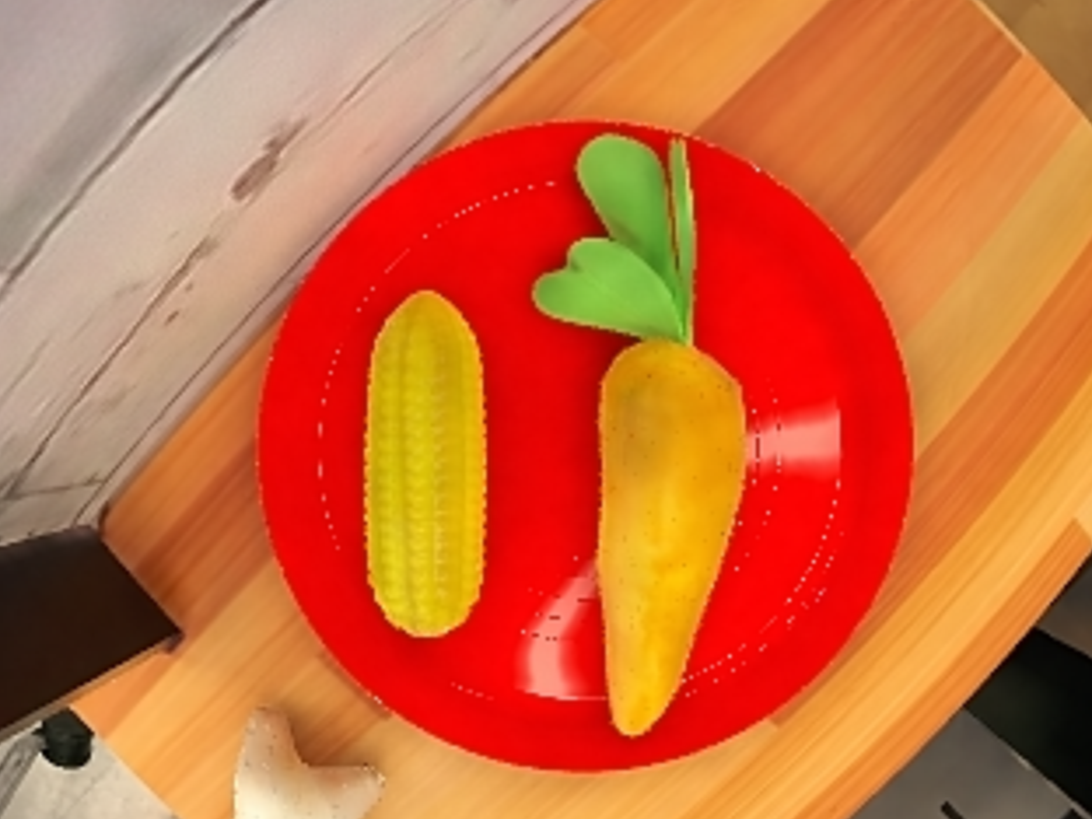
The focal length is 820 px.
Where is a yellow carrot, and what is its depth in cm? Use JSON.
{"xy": [694, 439], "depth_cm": 19.5}
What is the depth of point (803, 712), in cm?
23.5
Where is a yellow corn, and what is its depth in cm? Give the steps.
Pixel: (404, 481)
Edge pixels: (425, 291), (425, 636)
Span in the image = 636 - 291 = 345 px
Physical span: about 9.0 cm
Depth = focal length * physical span / span in the image = 820 * 9.0 / 345 = 21.4 cm
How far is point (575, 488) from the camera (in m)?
0.230
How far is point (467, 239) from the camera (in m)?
0.234
